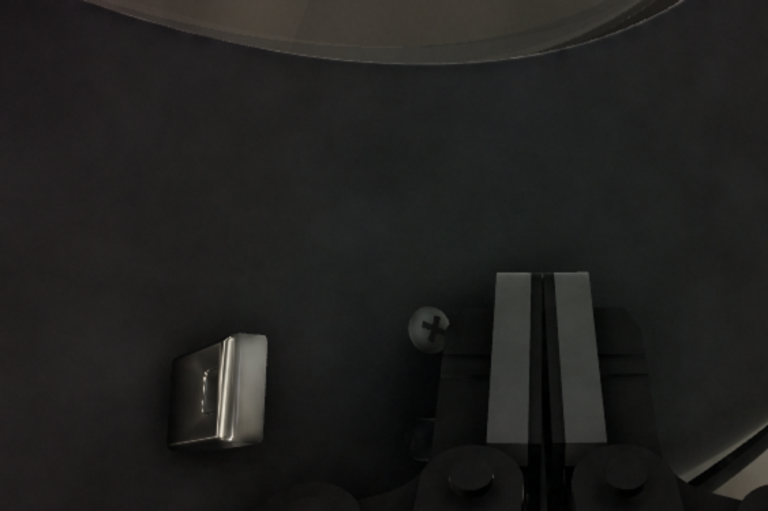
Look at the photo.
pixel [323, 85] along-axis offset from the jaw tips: 0.029 m
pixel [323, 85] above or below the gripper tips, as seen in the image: above
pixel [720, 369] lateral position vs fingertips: 0.033 m to the right
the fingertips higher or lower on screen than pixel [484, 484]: higher
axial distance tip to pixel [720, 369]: 0.027 m
